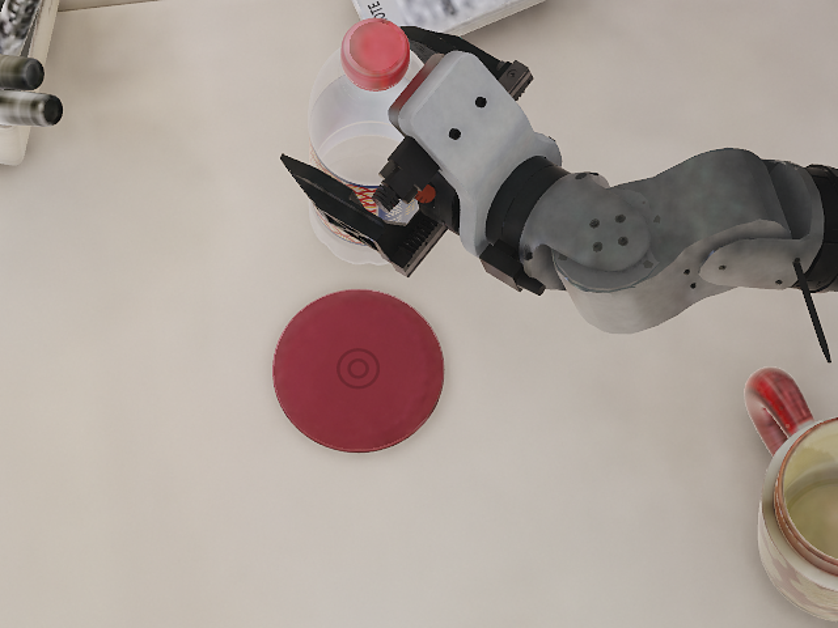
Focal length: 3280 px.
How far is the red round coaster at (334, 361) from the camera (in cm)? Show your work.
Physical size ≈ 9.0 cm
Edges: (272, 370), (443, 370)
Apparent size = 443 - 272 = 171 px
Depth = focal length · physical size / apparent size = 3280 · 9.0 / 171 = 172.6 cm
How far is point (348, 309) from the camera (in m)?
1.728
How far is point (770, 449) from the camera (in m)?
1.690
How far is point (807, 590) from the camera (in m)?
1.632
